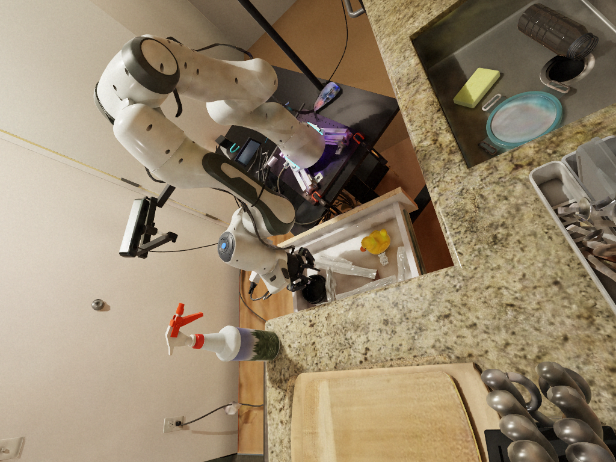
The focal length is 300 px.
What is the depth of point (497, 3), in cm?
85.4
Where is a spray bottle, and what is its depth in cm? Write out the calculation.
Pixel: (239, 343)
Opposite edges: (240, 328), (240, 360)
Size in the image = 360 - 328 = 32 px
True size: about 8.0 cm
Depth = focal length * true size / size in the image = 300 * 8.0 / 32 = 75.0 cm
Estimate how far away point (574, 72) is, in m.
0.758
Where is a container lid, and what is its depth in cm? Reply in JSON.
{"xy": [522, 126], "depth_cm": 76.3}
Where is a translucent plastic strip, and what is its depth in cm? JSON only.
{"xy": [348, 268], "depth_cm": 92.3}
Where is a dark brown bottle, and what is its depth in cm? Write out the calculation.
Pixel: (552, 22)
Opposite edges: (521, 14), (592, 51)
Size in the image = sqrt((592 - 521)^2 + (51 - 14)^2) = 80 px
True size: about 20.3 cm
Depth = focal length * true size / size in the image = 300 * 20.3 / 80 = 76.1 cm
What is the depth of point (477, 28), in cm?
91.2
